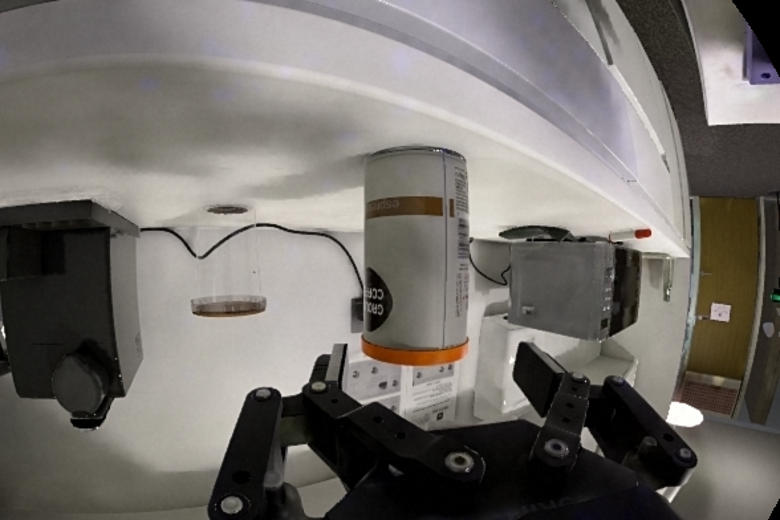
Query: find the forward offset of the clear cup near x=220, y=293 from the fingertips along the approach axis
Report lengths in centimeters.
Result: I'd say 18.8 cm.
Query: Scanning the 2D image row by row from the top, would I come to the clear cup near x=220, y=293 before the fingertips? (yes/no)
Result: Yes.
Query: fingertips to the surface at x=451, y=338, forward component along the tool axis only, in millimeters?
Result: About 29 mm.
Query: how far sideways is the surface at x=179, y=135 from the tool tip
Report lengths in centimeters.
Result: Close to 13.4 cm left.
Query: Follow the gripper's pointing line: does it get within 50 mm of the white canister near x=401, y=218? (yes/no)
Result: No
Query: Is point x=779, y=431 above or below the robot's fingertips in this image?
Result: In the image, point x=779, y=431 is below the robot's fingertips.
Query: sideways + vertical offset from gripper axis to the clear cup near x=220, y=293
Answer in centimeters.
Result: The gripper should go 20.4 cm left and 2.4 cm down.
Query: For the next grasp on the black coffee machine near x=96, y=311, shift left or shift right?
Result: That's left.
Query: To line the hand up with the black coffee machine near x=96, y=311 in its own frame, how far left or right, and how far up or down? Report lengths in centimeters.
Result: Shift 35.3 cm left and 3.0 cm down.
